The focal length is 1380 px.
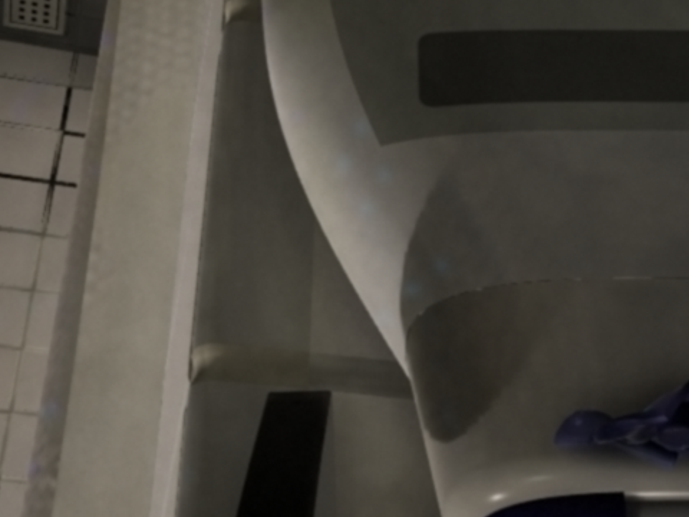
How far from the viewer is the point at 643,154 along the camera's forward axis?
0.174 m

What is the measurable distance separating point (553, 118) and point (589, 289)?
0.027 meters

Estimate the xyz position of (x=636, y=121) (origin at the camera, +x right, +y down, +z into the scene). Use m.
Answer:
(0.038, -0.018, 0.178)

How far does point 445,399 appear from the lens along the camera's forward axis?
162mm

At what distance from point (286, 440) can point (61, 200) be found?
146.2 cm

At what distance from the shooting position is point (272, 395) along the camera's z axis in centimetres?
15.5

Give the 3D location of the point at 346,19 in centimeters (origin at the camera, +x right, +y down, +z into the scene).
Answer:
(0.0, -3.4, 19.4)

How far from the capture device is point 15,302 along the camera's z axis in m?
1.481

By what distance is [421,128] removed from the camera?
0.589 feet

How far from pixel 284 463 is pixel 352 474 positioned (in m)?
0.059

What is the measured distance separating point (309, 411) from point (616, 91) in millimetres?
63

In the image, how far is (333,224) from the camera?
187 millimetres

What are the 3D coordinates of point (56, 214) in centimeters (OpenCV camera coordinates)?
(-32.0, -4.9, 155.7)

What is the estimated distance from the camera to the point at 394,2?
0.194 meters

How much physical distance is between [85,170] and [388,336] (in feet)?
1.626

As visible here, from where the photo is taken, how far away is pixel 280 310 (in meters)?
0.211

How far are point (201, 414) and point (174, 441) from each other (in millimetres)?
36

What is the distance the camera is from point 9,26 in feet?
5.486
